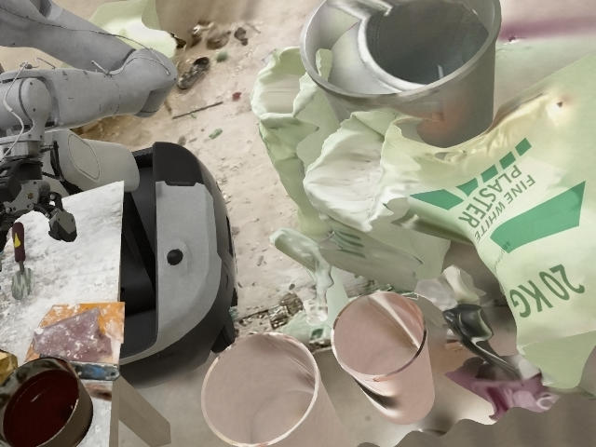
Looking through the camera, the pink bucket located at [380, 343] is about 2.1m away.
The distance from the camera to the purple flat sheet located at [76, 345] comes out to 1.5m.
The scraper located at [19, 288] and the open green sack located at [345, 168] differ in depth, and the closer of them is the scraper.
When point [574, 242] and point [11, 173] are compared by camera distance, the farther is point [574, 242].
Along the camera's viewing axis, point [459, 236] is 2.0m out.
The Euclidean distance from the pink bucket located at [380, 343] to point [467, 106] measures 0.7m.
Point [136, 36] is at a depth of 3.1m.
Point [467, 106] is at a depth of 2.1m.
